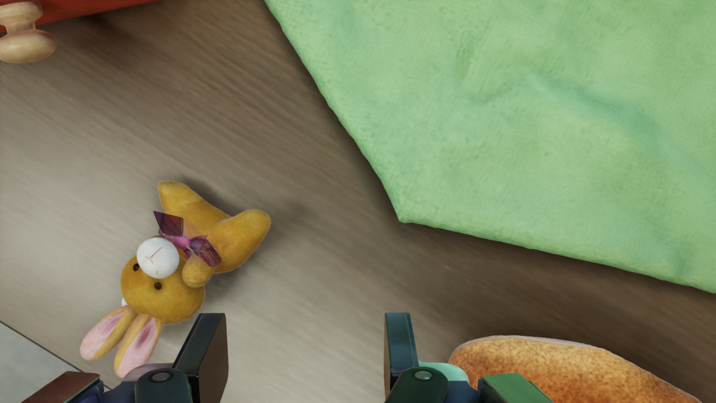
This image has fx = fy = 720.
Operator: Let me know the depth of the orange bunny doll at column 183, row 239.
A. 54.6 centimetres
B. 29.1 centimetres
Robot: B.
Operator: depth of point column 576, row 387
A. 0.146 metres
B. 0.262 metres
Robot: B.
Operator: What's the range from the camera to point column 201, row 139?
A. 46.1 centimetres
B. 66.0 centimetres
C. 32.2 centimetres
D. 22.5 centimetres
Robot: C.
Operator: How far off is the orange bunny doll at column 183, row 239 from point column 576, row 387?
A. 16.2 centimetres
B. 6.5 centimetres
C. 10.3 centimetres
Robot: A.
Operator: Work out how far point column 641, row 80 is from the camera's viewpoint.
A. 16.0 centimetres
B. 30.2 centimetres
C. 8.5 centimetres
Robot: B.
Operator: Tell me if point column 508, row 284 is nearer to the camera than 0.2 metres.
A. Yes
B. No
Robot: B.
